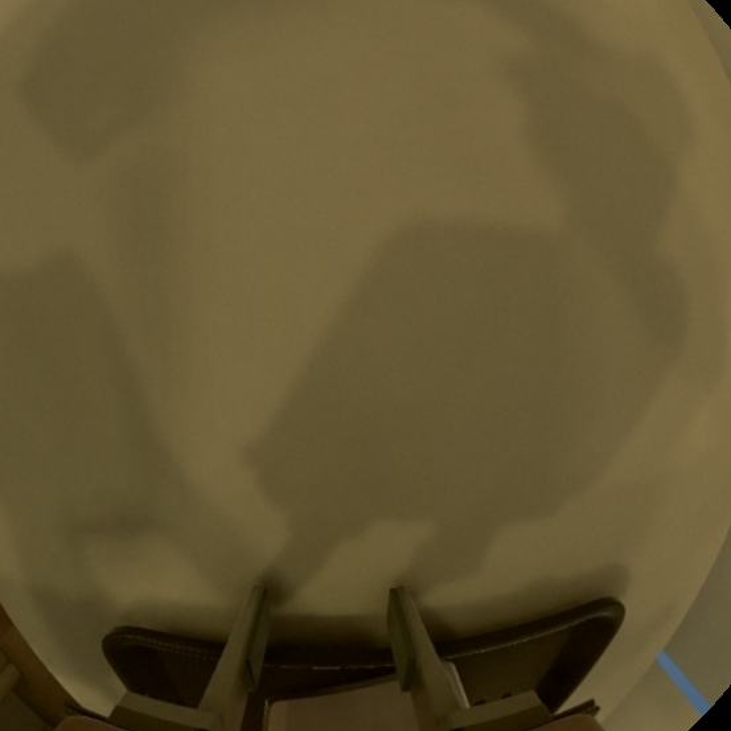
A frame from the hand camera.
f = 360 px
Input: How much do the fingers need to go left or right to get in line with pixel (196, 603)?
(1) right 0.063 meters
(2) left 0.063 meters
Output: 2
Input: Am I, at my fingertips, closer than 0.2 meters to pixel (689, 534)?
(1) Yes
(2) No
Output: 2
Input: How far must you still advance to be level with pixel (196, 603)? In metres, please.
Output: 0.006 meters
